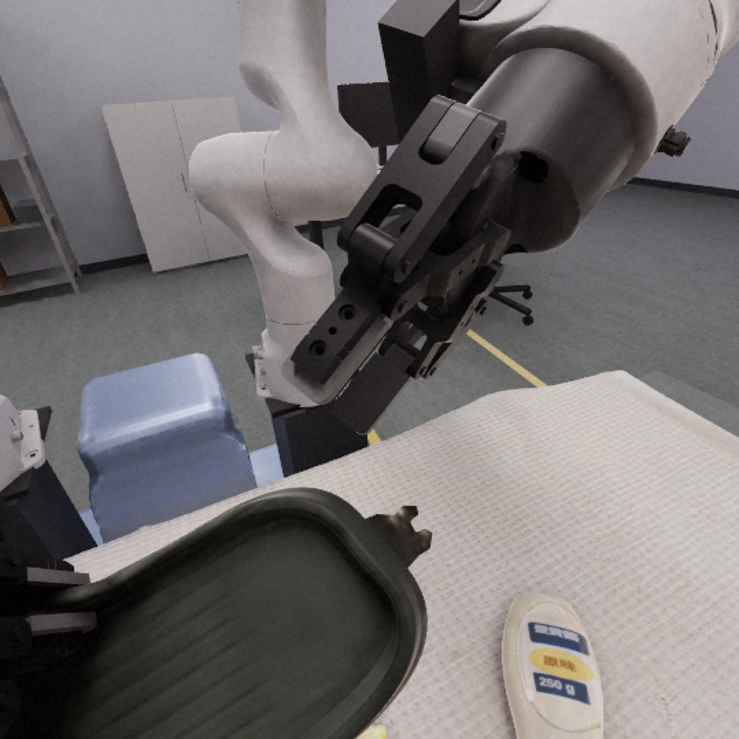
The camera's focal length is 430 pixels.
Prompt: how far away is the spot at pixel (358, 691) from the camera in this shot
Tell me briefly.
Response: Roughly 6.0 in.

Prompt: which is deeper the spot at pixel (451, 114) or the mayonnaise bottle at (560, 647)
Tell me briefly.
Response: Looks like the mayonnaise bottle at (560, 647).

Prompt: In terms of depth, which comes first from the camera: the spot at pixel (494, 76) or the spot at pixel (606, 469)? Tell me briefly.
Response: The spot at pixel (494, 76) is closer to the camera.

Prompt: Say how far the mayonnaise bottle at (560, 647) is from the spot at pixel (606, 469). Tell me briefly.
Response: Just about 10.8 in.

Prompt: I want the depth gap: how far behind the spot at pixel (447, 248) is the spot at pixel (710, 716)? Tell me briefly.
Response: The spot at pixel (710, 716) is 7.2 in farther back.

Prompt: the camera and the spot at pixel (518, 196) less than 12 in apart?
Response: Yes.

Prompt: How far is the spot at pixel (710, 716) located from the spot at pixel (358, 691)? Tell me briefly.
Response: Just about 14.4 in.

